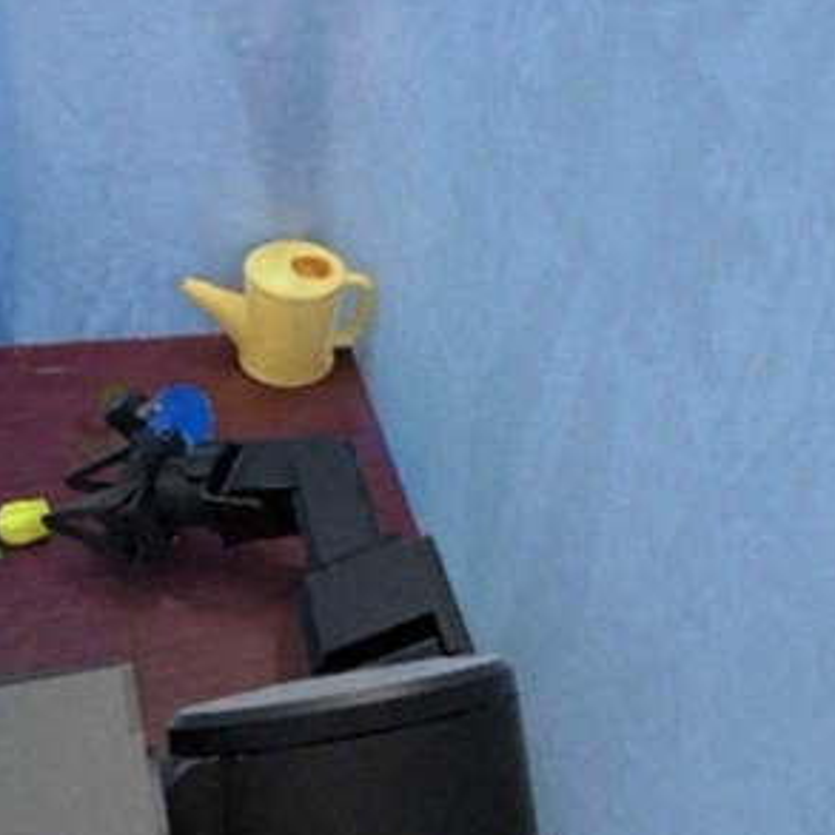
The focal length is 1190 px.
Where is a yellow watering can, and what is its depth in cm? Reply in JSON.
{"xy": [269, 337], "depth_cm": 119.2}
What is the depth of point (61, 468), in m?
1.075
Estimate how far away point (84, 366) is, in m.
1.184
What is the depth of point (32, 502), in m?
0.997
